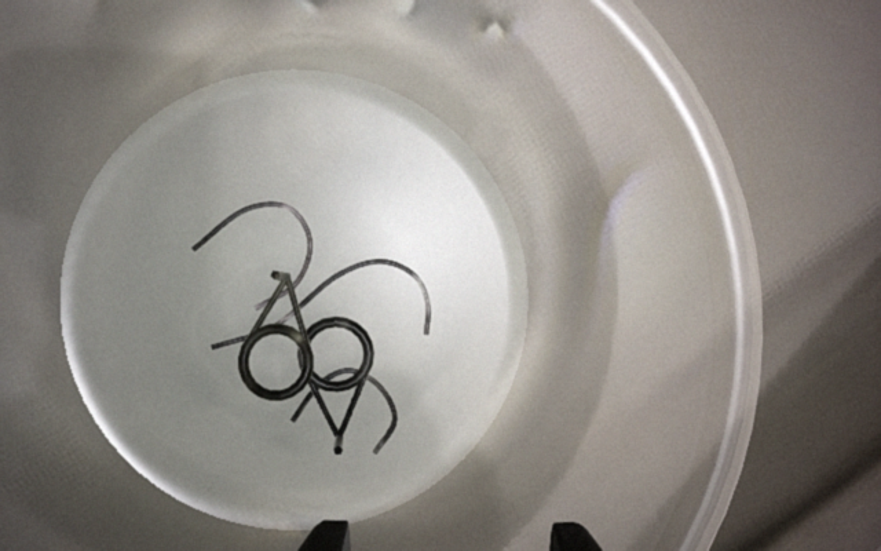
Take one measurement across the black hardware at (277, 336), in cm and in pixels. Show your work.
Real span ≈ 1.0 cm
Opposite edges: (253, 326), (312, 351)
Span in the image = √((312 - 253)² + (351 - 326)²) = 64 px
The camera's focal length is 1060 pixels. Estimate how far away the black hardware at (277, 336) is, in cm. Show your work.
Distance = focal length × real span / span in the image = 1060 × 1.0 / 64 = 16.6 cm
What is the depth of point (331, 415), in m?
0.17
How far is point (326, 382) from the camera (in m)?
0.17
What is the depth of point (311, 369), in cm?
16.7
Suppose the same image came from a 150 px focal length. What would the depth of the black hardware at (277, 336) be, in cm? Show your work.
Distance = focal length × real span / span in the image = 150 × 1.0 / 64 = 2.3 cm
